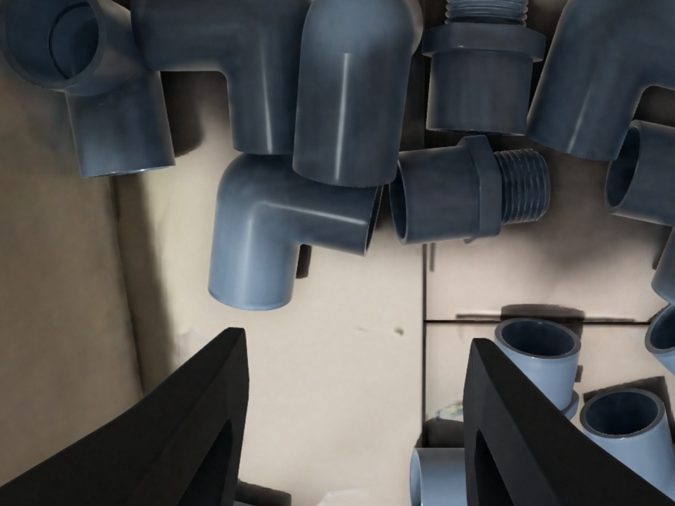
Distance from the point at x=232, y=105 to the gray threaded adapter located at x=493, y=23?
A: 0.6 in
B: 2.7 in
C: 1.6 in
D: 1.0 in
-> B: 2.7 in
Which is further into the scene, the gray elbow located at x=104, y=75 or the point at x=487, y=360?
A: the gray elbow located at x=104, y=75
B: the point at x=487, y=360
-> A: the gray elbow located at x=104, y=75
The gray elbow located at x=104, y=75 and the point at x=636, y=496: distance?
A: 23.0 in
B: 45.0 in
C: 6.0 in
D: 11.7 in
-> C: 6.0 in
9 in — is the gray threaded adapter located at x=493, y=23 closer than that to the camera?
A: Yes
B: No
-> A: Yes
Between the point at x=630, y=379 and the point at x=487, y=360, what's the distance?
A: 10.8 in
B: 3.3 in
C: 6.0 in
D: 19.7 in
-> C: 6.0 in
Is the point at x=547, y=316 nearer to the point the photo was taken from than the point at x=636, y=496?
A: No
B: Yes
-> A: No
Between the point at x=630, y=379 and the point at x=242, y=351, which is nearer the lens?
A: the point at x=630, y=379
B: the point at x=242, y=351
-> B: the point at x=242, y=351
